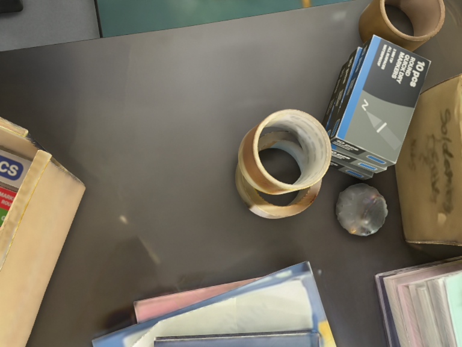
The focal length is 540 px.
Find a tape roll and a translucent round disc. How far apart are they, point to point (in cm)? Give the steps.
Tape roll: at (303, 197), depth ≈ 64.0 cm
Translucent round disc: at (364, 200), depth ≈ 67.5 cm
Difference across the image ≈ 8.1 cm
Depth difference = 67.5 − 64.0 = 3.5 cm
Distance = √(difference across the image² + depth difference²) = √(8.1² + 3.5²) = 8.8 cm
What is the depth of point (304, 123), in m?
0.59
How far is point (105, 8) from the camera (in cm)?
147.4
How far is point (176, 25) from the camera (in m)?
1.50
